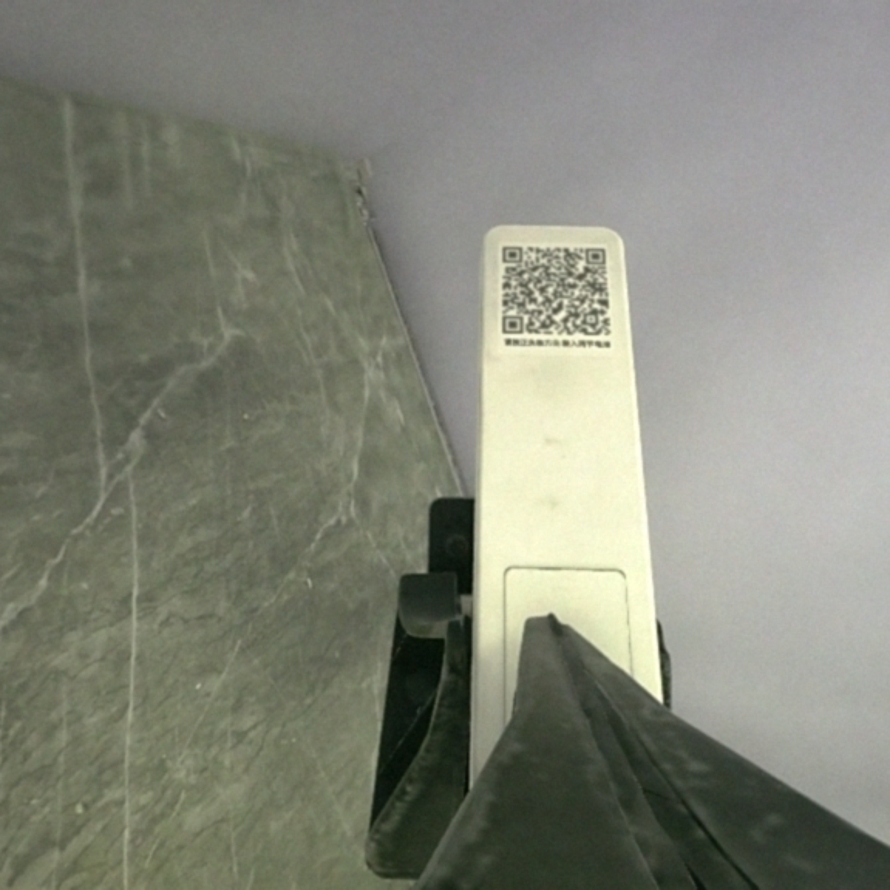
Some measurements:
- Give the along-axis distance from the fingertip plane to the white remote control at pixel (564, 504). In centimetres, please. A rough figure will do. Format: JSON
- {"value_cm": 4}
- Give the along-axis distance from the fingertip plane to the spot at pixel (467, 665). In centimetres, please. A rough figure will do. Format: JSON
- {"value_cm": 1}
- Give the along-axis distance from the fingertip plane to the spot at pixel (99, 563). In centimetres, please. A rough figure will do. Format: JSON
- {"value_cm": 22}
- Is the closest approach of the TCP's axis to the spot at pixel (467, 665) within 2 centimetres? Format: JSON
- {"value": false}
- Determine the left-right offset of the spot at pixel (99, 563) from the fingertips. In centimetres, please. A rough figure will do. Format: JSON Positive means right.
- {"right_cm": -25}
